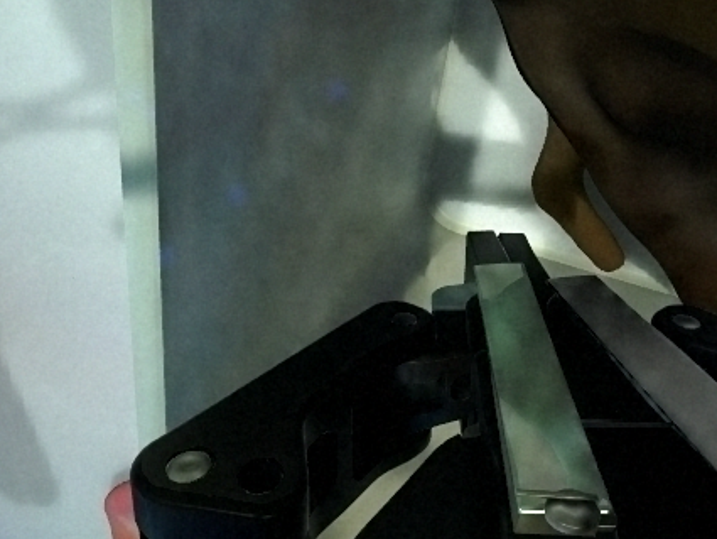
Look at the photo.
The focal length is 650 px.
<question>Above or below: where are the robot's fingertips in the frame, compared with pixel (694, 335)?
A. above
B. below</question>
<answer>A</answer>
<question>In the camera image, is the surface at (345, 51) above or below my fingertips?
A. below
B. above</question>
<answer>B</answer>
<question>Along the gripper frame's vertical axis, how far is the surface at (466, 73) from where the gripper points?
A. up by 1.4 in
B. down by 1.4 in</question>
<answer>A</answer>
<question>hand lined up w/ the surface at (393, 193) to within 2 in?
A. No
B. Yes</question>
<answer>B</answer>
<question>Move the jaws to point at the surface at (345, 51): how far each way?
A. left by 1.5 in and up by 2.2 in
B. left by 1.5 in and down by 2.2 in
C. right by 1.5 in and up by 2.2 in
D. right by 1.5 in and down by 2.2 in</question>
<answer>A</answer>
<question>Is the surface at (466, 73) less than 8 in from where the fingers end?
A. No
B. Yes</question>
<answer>B</answer>
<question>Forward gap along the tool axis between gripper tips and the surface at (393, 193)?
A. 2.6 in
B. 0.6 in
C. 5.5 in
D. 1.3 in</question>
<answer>A</answer>
